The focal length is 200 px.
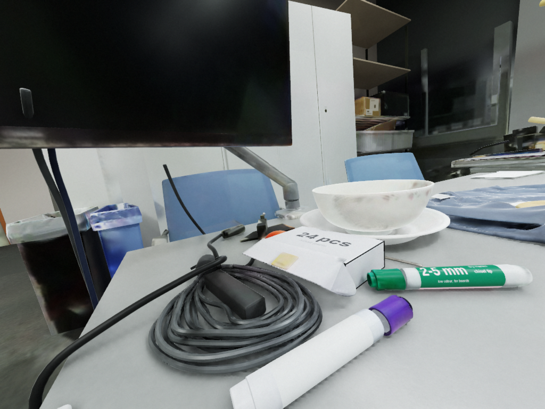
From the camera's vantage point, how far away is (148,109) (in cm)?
23.9

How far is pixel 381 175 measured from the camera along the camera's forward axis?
1.13 m

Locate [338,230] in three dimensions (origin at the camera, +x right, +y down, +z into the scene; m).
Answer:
(0.119, 0.047, 0.367)

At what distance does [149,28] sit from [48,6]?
0.08 m

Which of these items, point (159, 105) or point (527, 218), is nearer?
point (159, 105)

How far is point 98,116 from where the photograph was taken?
0.699ft

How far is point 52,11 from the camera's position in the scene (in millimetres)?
186

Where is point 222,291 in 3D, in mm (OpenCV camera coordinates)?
(-46, 80, 188)

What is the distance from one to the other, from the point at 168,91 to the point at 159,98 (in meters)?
0.01

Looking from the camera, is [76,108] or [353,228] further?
[353,228]

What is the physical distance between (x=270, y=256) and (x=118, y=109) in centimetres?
23.0

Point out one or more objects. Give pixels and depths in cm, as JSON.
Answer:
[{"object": "white bowl", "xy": [403, 205], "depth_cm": 25.9}, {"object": "white marker", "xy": [319, 350], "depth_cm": 11.3}, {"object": "small white box", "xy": [304, 254], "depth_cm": 20.3}, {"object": "green marker", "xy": [522, 278], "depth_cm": 16.7}]

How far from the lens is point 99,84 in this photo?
0.692 feet

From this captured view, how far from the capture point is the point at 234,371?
12.4cm

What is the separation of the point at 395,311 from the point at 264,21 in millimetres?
407

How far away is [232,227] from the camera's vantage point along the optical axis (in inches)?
15.83

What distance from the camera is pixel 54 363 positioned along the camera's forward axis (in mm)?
136

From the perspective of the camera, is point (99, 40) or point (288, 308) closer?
point (288, 308)
